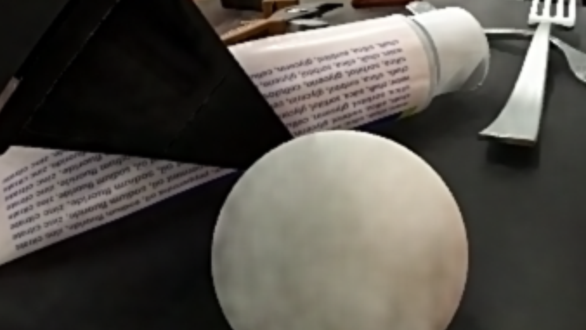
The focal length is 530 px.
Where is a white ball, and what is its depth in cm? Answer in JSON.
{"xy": [344, 271], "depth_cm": 6.2}
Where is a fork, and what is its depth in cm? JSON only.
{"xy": [522, 105], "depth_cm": 16.5}
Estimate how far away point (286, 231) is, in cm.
6.5
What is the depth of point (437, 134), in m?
0.162
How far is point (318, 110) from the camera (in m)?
0.145
